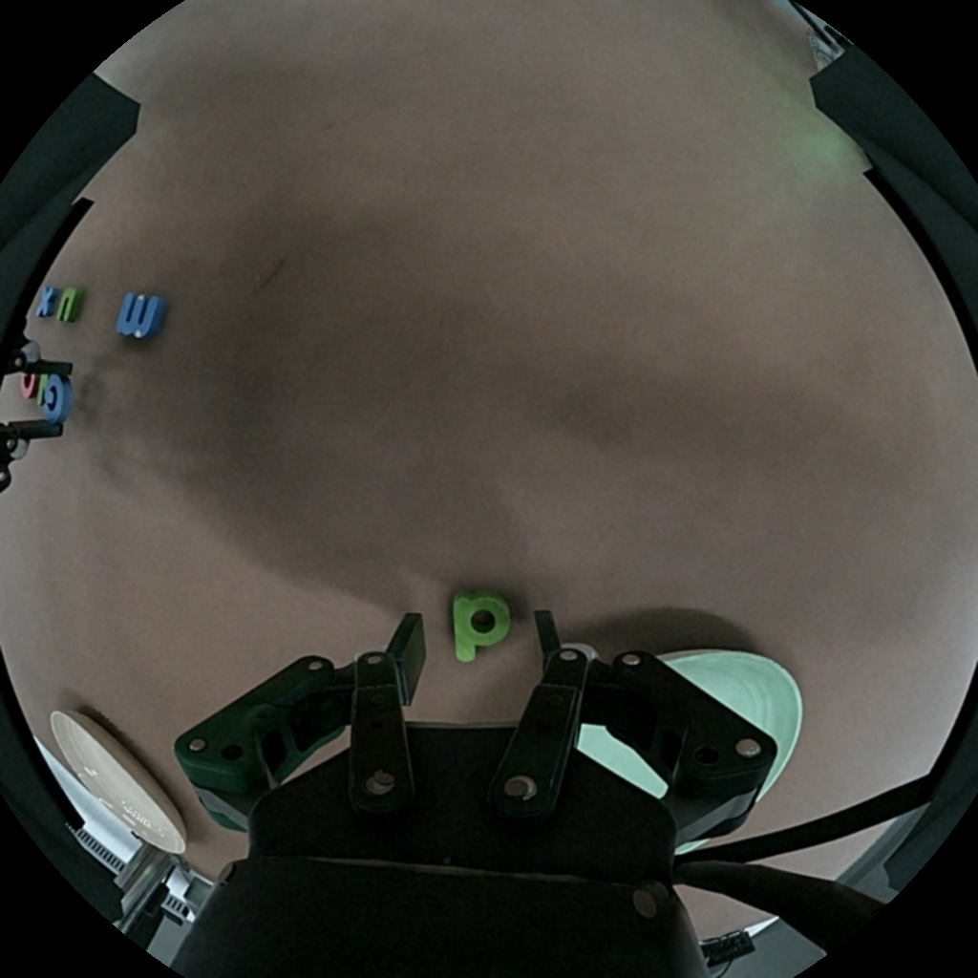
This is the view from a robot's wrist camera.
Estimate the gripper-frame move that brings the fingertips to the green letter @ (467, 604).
0.2 inches left, then 0.4 inches up, then 0.3 inches forward
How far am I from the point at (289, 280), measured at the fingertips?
7.1 inches
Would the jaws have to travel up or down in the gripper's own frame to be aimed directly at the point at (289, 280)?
up
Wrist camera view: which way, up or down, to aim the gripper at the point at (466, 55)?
up
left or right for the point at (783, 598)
right
